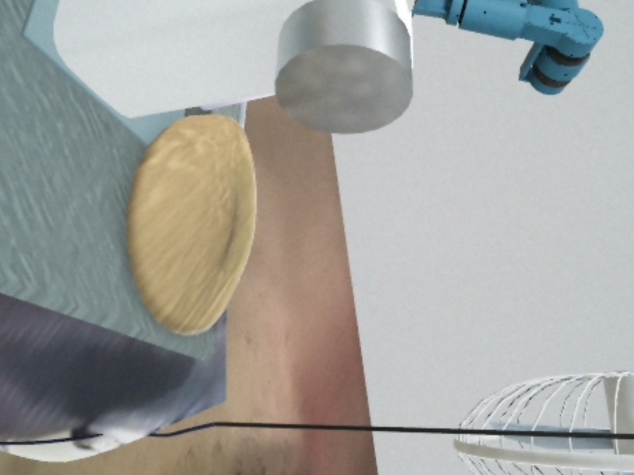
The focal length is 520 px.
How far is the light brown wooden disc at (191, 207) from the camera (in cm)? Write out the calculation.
Physical span ≈ 20.9 cm
Endpoints: (191, 115), (191, 334)
Span in pixels = 334 − 115 = 219 px
Distance = focal length × physical span / span in pixels = 520 × 20.9 / 219 = 49.6 cm
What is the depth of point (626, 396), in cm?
55.9
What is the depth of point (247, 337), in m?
2.437
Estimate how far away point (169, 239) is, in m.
0.446
